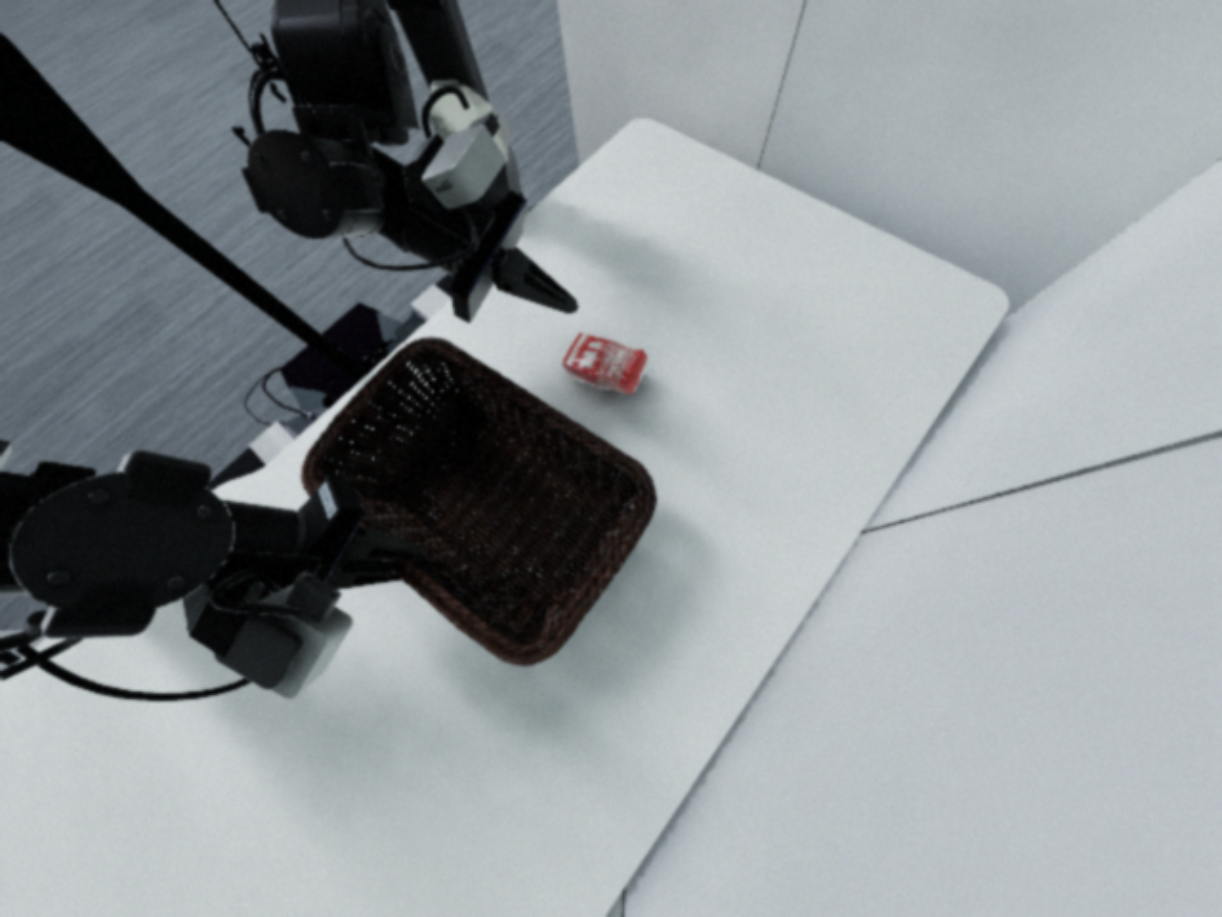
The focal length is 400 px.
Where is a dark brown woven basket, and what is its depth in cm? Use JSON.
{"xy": [556, 543], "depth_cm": 41.4}
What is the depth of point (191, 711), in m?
0.396
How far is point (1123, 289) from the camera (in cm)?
31.9
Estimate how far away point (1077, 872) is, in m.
0.114
